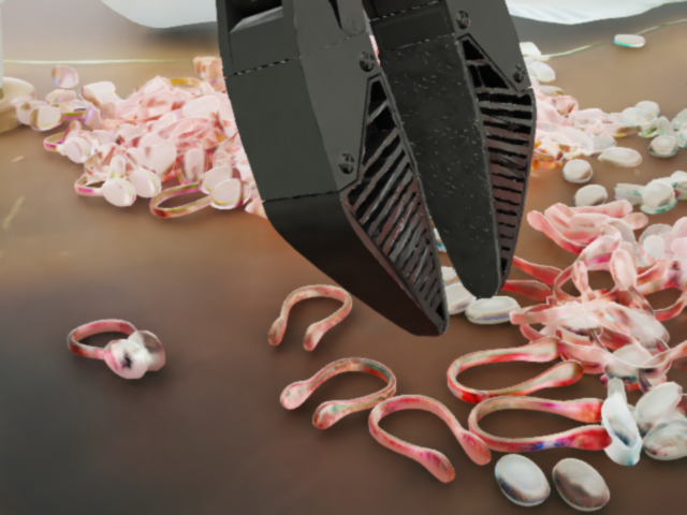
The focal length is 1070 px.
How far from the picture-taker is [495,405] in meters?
0.30

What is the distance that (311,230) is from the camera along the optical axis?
0.25 metres

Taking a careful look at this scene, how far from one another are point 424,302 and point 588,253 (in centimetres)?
12.6

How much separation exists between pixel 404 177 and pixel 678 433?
102 millimetres

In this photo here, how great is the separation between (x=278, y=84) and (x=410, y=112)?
0.06 metres

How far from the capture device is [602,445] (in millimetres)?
280

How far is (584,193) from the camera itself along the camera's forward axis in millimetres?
415

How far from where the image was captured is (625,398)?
11.46 inches

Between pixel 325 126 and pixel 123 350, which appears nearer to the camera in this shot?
pixel 325 126

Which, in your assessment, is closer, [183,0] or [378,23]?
[378,23]

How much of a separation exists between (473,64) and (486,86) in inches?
0.55

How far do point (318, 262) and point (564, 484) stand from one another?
82 mm

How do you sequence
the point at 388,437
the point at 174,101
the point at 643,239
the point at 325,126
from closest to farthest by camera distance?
the point at 325,126, the point at 388,437, the point at 643,239, the point at 174,101

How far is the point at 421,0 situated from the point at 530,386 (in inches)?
4.41

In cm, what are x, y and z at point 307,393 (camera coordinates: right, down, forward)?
(-1.0, 3.9, 30.6)

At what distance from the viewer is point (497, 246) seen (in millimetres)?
278

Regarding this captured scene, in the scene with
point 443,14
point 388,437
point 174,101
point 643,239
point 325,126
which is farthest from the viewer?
point 174,101

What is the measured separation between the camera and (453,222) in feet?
0.93

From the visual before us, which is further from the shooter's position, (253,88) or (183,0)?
(183,0)

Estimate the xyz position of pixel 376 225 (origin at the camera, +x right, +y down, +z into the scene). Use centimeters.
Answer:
(0.7, -0.7, 24.3)

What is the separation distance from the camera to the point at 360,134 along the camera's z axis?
239mm

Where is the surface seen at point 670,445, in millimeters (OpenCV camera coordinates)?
(84, 48, 275)

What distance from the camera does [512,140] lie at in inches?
11.14
